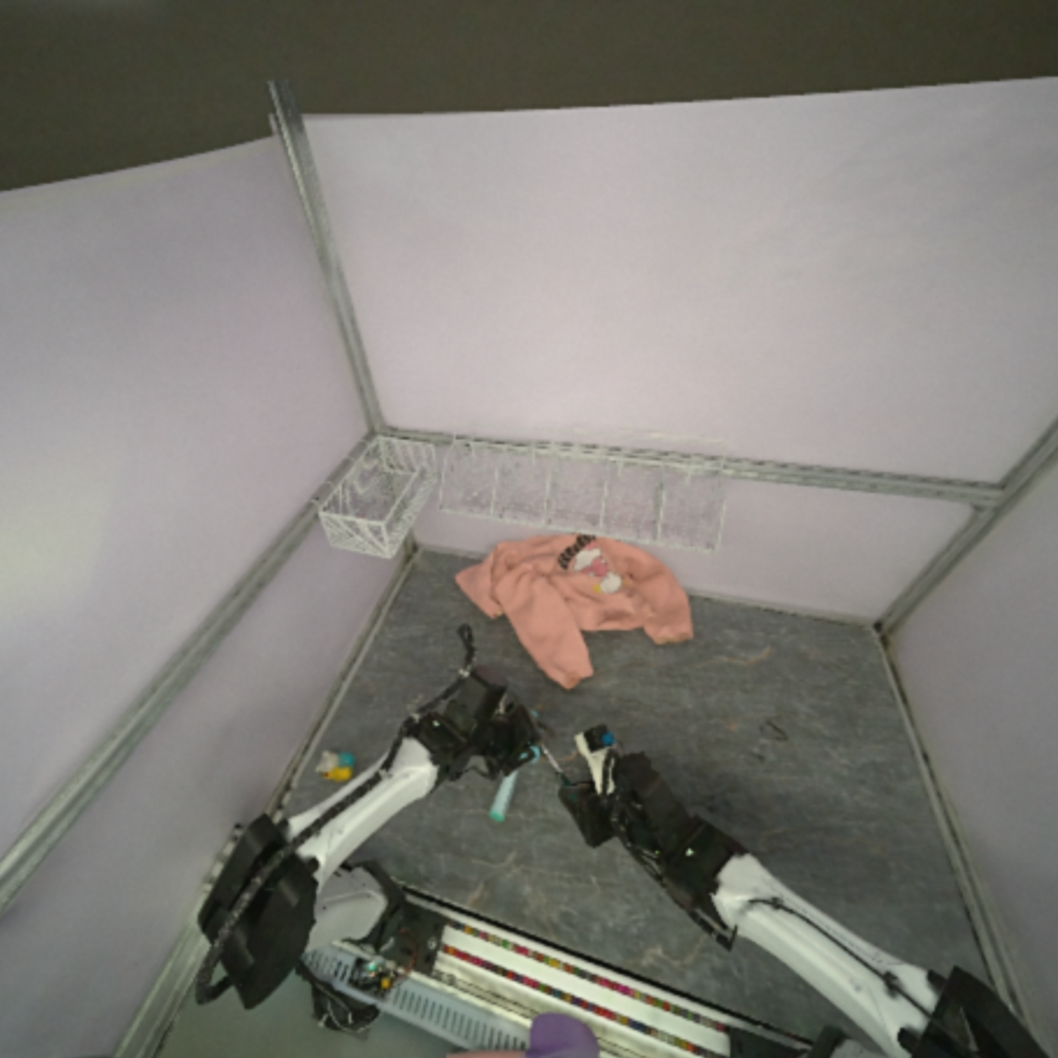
1. What is the maximum extent of the white mesh basket at (356, 473)? Answer in metres.
0.285 metres
2. How wide is the white mesh basket at (356, 473)? Answer in metres.
0.175 metres
3. how far between the pink sweatshirt at (608, 570) and the white mesh basket at (356, 473)
Answer in metres.
0.619 metres
